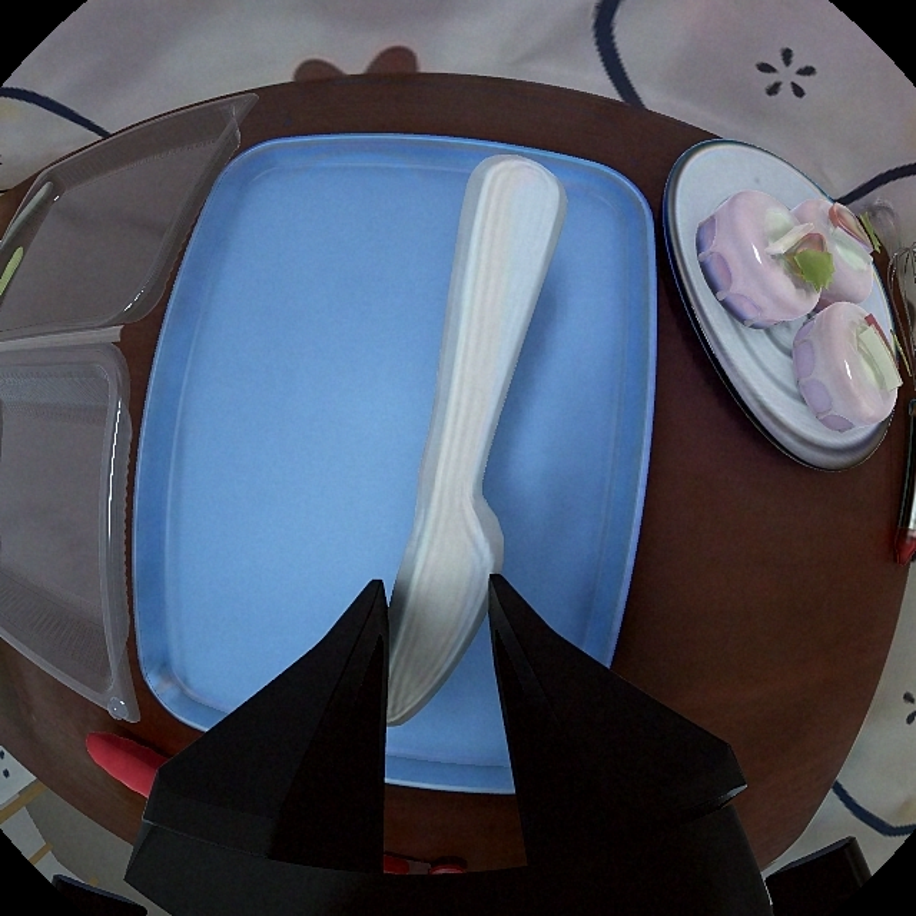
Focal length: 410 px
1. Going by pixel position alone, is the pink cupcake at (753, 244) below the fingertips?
No.
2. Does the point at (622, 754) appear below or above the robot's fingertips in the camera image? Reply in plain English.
In the camera image, the point at (622, 754) is below the robot's fingertips.
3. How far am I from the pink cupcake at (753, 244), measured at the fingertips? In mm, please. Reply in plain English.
Close to 184 mm.
